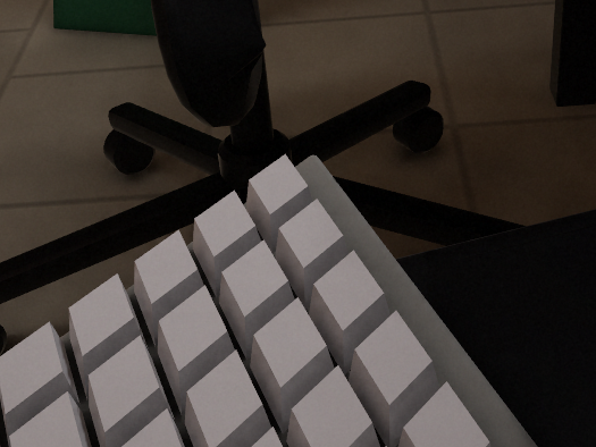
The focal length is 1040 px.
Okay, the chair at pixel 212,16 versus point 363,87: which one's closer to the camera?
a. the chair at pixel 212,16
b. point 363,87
a. the chair at pixel 212,16

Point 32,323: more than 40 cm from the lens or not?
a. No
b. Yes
b. Yes

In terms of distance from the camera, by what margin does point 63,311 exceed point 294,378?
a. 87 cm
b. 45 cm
a. 87 cm

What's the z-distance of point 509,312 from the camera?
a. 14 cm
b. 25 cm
b. 25 cm

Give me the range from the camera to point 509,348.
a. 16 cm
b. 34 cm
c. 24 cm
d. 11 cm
c. 24 cm

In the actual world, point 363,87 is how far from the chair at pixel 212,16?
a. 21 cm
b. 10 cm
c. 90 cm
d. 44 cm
c. 90 cm

